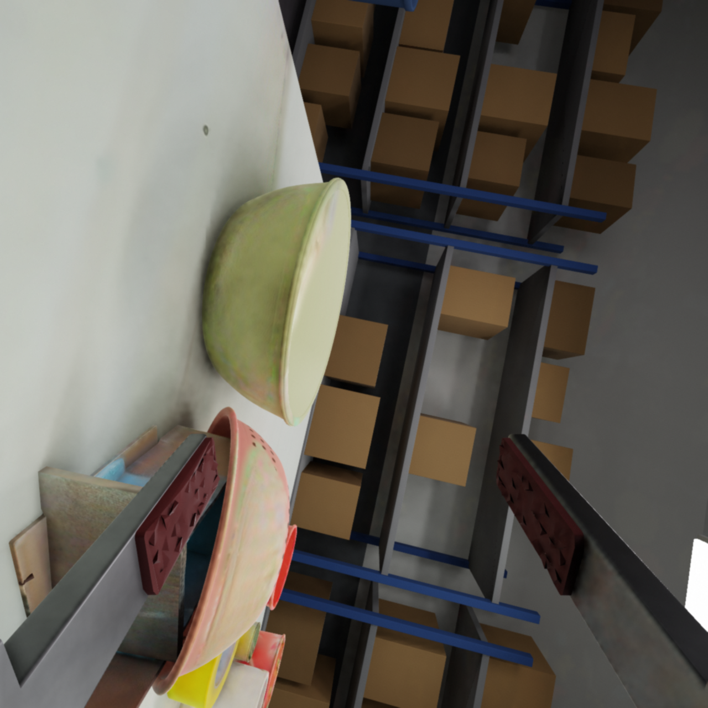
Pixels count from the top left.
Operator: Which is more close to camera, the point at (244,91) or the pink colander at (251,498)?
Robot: pink colander at (251,498)
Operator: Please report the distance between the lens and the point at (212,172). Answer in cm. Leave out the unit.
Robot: 35.9
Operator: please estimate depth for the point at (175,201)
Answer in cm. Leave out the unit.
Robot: 31.2
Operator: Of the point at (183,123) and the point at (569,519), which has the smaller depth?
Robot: point at (569,519)
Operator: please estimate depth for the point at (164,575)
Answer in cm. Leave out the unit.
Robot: 8.4
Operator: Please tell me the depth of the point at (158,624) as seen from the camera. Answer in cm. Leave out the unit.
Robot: 26.0
